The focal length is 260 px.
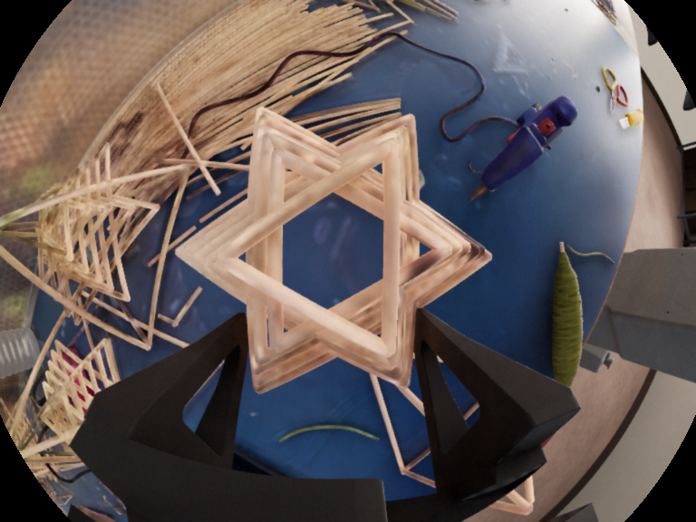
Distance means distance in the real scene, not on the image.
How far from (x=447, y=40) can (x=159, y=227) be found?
1.177ft

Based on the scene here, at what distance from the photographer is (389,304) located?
0.233 ft

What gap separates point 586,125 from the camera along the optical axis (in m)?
0.227

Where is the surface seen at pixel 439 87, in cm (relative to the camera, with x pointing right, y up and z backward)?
(9.1, 17.1, -20.8)

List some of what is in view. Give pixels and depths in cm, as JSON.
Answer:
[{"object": "glue gun cord", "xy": [236, 99], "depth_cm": 18.1}, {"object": "hot glue gun", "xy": [539, 136], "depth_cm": 14.4}, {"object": "green twine spool", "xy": [568, 323], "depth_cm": 18.9}]

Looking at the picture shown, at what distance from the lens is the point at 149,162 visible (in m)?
0.181

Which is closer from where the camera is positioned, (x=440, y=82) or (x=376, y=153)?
(x=376, y=153)

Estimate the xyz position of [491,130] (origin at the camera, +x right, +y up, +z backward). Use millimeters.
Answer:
(144, 130, -212)

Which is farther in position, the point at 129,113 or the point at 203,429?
the point at 129,113

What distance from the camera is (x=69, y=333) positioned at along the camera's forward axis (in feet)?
0.586

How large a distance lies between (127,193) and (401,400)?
31.8cm

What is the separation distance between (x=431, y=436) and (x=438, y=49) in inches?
13.04

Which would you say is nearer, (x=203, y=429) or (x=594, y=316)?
(x=203, y=429)

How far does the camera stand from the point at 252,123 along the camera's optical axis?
193 millimetres

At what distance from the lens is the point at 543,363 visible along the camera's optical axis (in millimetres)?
220

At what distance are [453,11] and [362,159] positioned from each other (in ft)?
1.153

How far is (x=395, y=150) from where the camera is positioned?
0.069 meters

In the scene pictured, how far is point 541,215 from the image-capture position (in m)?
0.217
